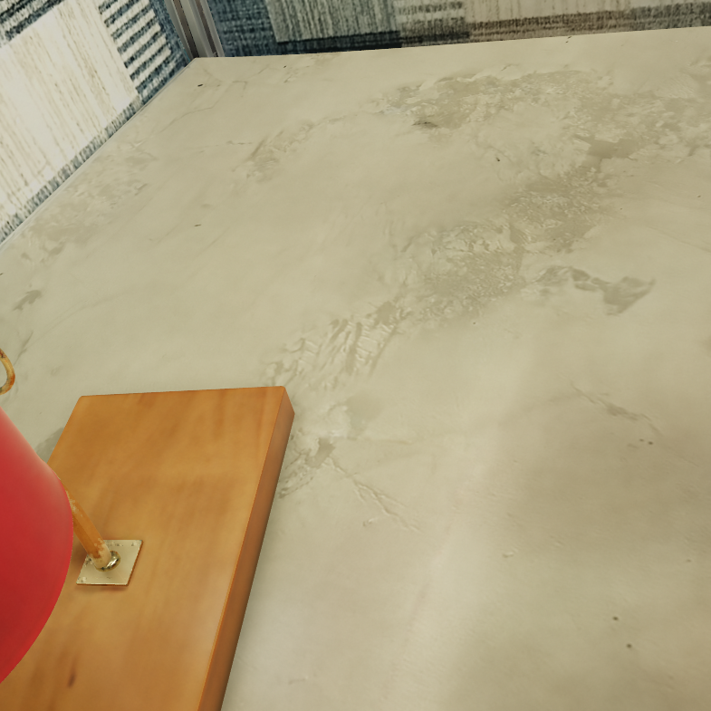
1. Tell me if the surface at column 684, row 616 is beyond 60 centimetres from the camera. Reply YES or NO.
NO.
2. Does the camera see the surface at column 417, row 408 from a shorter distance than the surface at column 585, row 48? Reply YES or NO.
YES.
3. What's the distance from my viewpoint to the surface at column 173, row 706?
About 29.4 centimetres.
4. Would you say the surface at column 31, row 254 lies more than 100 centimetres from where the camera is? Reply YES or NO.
NO.
